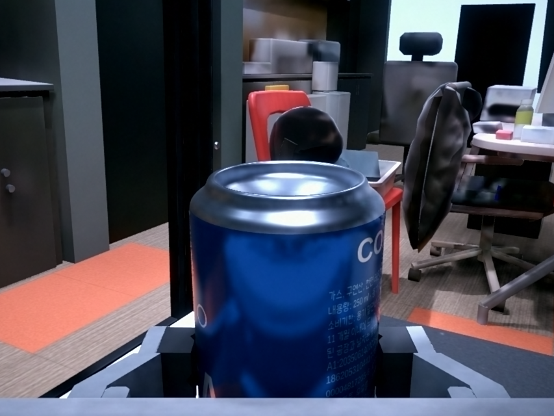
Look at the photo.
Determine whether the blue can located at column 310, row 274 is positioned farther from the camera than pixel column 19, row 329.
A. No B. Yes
A. No
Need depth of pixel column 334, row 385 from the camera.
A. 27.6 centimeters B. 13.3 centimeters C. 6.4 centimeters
B. 13.3 centimeters
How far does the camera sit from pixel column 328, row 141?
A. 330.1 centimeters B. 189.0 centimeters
B. 189.0 centimeters
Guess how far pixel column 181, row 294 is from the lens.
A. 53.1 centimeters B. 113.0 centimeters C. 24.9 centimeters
A. 53.1 centimeters
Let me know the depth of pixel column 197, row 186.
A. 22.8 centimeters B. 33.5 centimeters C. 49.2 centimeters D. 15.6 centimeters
C. 49.2 centimeters
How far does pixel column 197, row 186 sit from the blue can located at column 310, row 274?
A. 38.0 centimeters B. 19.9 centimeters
A. 38.0 centimeters
